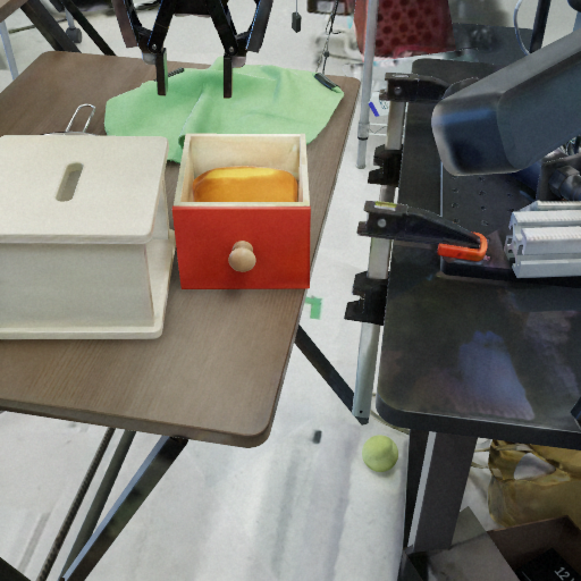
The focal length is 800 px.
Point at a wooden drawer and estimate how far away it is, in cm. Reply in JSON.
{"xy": [237, 242], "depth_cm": 68.5}
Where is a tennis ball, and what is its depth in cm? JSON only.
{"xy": [378, 452], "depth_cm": 139.0}
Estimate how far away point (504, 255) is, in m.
0.67
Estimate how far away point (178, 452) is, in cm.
62.5
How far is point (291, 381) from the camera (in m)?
1.60
